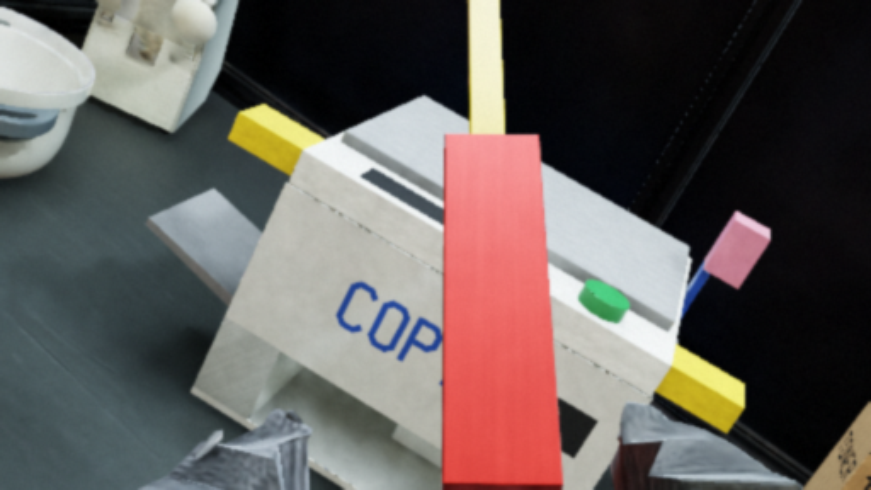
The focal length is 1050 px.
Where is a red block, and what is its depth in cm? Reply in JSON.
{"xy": [480, 301], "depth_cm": 14.6}
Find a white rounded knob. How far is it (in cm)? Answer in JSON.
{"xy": [186, 16], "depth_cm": 63.4}
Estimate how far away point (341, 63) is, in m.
0.786
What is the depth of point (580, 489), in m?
0.426
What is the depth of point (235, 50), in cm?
83.4
